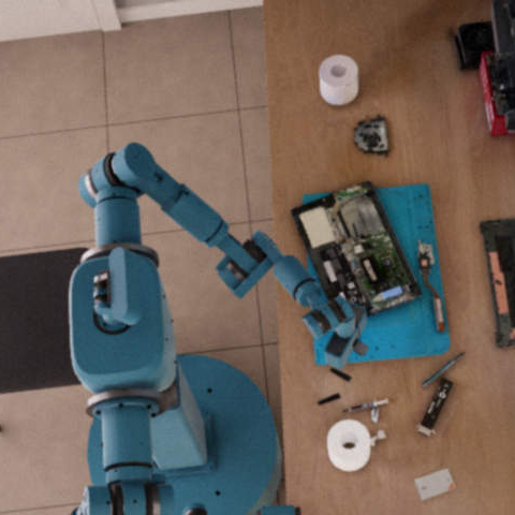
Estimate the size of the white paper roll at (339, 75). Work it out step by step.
Real size ≈ 13.9 cm
Endpoints: (339, 54), (339, 104)
Apparent size = 104 − 54 = 50 px
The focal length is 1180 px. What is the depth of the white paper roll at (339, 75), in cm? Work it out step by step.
Depth = focal length × real size / apparent size = 1180 × 13.9 / 50 = 328.0 cm
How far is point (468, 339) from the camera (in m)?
3.02
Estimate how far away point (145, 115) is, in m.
4.23
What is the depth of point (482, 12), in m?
3.44
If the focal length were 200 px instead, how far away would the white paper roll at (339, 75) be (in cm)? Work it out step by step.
Depth = focal length × real size / apparent size = 200 × 13.9 / 50 = 55.6 cm
